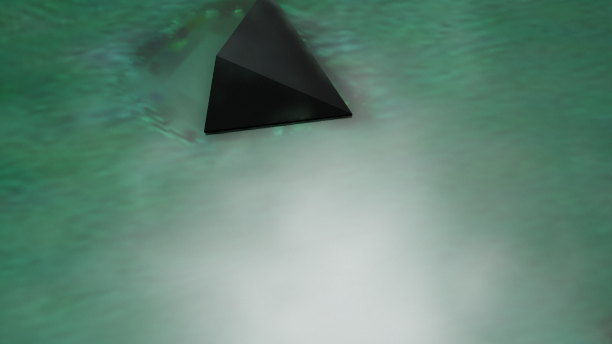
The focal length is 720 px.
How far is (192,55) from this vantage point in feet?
0.927

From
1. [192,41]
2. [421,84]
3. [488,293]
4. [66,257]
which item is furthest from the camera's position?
[192,41]

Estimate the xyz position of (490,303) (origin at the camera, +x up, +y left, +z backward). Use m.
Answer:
(-0.041, -0.057, -0.222)

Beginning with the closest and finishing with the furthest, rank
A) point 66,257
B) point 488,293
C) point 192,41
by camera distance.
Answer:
point 488,293 < point 66,257 < point 192,41

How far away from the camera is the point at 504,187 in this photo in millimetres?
241

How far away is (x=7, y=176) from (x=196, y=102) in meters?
0.074

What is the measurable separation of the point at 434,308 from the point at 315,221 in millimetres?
49

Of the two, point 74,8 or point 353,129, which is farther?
point 74,8

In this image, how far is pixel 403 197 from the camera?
0.798 ft

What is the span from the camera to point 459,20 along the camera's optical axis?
278 mm

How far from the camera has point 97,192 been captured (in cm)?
25.6

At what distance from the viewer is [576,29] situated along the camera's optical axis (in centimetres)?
27.1

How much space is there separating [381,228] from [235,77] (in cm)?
7.5

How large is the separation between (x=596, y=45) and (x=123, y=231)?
184 millimetres

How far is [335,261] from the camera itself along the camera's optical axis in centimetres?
23.4

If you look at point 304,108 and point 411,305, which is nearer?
point 411,305

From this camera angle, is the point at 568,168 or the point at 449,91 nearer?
the point at 568,168

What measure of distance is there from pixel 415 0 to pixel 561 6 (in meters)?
0.056

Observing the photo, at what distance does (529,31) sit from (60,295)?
19.4cm

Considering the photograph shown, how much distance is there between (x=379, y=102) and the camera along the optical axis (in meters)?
0.263

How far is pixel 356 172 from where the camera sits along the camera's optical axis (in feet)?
0.819

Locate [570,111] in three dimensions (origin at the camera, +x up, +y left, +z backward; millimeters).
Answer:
(21, -93, -254)

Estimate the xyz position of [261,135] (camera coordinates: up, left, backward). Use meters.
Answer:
(0.013, 0.016, -0.261)
